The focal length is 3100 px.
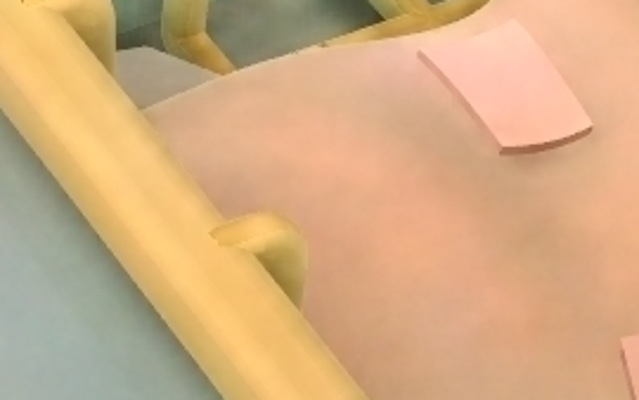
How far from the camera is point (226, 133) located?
0.305 metres

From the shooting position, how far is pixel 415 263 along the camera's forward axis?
0.292 m

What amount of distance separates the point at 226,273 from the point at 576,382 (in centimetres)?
6.0

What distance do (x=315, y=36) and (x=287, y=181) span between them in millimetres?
52

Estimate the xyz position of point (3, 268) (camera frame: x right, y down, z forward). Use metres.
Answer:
(-0.025, 0.005, 0.246)

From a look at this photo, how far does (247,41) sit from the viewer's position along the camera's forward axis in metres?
0.346

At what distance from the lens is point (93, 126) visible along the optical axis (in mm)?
248

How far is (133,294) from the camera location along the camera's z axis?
246 mm

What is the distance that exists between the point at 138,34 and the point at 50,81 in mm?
93

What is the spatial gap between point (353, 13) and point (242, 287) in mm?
117

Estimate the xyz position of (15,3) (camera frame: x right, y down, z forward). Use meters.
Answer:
(-0.025, -0.016, 0.256)

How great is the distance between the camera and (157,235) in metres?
0.241

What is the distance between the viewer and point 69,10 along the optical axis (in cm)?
25.8

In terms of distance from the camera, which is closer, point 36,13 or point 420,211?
point 36,13

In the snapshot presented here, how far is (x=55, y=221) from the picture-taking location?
0.822ft

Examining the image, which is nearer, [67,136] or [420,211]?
[67,136]
